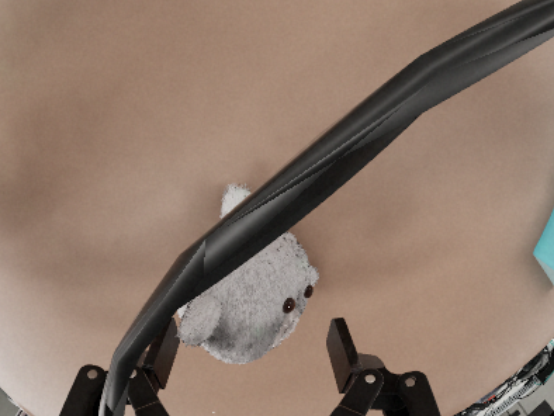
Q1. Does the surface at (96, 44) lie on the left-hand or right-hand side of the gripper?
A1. left

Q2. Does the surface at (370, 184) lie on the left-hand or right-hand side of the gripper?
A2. right

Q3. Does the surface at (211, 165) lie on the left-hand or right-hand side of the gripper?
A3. left

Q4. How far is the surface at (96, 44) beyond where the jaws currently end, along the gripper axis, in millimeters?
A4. 62

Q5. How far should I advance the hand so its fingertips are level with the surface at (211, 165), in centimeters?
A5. 6.1

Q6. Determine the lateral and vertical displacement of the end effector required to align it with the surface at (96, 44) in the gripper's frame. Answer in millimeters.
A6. left 125, then up 177

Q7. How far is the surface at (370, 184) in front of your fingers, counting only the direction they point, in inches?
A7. 2.4

